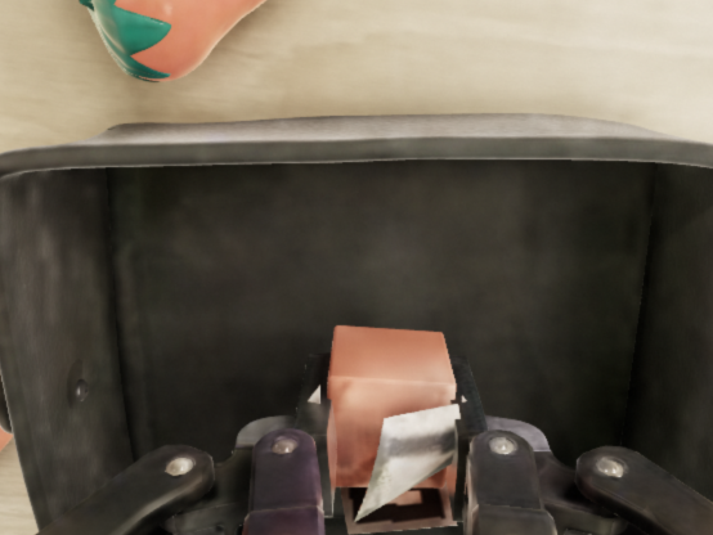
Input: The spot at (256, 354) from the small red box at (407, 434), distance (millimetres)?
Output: Around 80mm.
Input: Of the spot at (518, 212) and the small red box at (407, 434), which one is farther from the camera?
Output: The spot at (518, 212).
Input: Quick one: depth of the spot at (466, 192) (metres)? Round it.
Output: Around 0.18m.
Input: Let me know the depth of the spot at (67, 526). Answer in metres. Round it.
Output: Around 0.09m.
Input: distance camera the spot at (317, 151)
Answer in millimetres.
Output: Around 120mm.
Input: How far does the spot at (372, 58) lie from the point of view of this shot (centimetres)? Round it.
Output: Around 18cm.
